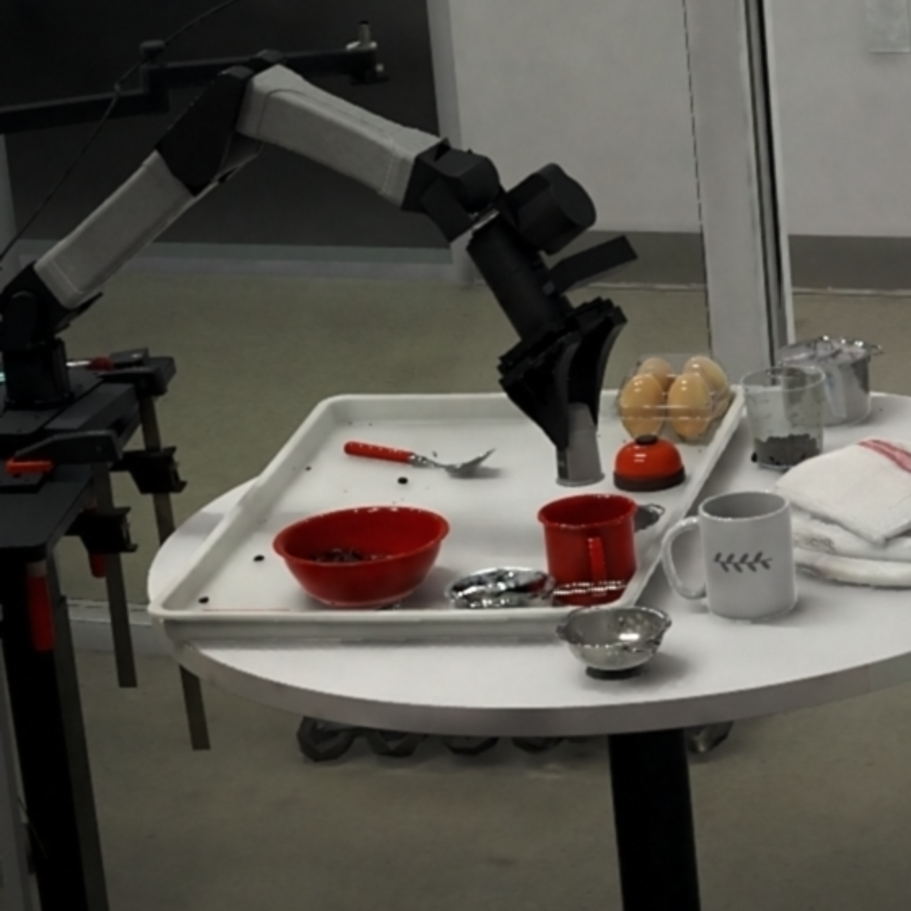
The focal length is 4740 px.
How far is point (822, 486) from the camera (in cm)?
432.8
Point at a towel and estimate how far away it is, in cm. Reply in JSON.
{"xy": [887, 476], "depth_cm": 432.3}
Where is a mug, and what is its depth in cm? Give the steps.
Location: (758, 561)
Endpoints: (662, 561), (793, 552)
Apparent size = √((793 - 662)² + (561 - 552)²) = 131 px
Actual size ≈ 11.9 cm
Depth = focal length · actual size / apparent size = 4740 · 11.9 / 131 = 430.6 cm
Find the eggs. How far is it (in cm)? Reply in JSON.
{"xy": [664, 396], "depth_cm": 468.1}
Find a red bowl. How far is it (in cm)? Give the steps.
Location: (403, 532)
Endpoints: (282, 557), (438, 557)
Apparent size = 438 - 282 = 156 px
Actual size ≈ 14.2 cm
Depth = focal length · actual size / apparent size = 4740 · 14.2 / 156 = 431.5 cm
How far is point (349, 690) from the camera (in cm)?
413.8
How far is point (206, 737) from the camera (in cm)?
480.7
